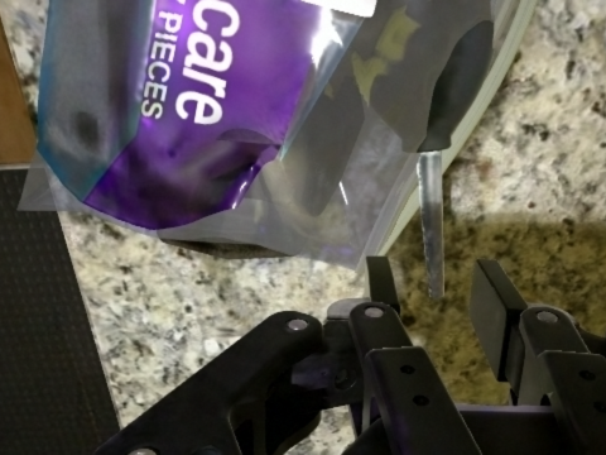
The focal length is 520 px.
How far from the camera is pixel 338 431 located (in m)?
0.295

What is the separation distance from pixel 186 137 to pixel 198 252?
0.267 feet

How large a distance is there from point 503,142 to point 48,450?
164.5 cm

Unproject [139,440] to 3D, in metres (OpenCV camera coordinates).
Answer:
(-0.026, 0.034, 0.084)

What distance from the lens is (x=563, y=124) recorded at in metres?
0.218

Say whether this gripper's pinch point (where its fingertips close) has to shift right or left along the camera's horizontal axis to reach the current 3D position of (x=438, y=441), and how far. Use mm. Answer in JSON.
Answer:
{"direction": "left", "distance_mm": 21}

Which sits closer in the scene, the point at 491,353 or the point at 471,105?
the point at 491,353

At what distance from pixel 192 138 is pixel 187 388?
0.331 ft

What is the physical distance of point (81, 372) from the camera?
54.37 inches

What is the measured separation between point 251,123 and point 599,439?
13.1cm

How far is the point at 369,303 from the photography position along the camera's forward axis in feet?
0.414

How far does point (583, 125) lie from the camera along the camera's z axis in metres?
0.217

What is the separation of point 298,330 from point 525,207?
0.530 feet

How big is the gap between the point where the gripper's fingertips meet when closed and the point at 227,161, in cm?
9.2

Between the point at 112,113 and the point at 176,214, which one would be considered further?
the point at 176,214

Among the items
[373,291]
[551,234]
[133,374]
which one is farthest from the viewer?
[133,374]

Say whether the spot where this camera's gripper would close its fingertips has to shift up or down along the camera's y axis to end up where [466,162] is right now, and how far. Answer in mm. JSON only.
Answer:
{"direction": "up", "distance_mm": 48}

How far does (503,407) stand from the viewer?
0.310 ft

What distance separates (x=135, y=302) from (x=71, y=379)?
50.79 inches

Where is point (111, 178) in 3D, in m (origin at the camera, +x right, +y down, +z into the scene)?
(-0.072, -0.018, 0.200)

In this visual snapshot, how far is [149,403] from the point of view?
294mm

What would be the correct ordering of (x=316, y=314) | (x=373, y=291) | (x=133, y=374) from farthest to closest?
(x=133, y=374) > (x=316, y=314) > (x=373, y=291)

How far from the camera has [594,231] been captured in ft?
0.778

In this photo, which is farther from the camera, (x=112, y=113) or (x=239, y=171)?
(x=239, y=171)

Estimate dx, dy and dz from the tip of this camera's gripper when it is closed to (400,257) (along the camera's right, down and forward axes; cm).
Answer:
(0.6, -0.4, 8.0)

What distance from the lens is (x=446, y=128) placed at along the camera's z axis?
0.176 m

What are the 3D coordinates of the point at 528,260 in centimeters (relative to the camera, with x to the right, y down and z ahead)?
(11.0, 1.6, 24.5)
